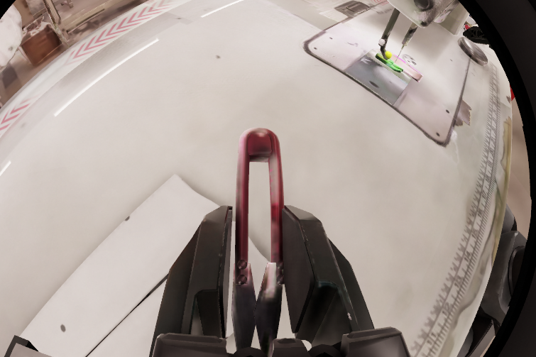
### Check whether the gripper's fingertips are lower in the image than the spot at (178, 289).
No.

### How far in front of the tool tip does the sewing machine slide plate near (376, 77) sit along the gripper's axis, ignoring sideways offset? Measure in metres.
The sewing machine slide plate near (376, 77): 0.170 metres.

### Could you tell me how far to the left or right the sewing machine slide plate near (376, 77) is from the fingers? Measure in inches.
Close to 5.0 inches to the right.

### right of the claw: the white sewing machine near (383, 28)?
yes

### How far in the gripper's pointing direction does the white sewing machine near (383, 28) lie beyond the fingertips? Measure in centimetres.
Around 27.0 centimetres forward.

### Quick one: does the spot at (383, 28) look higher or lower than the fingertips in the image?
The spot at (383, 28) is higher in the image.

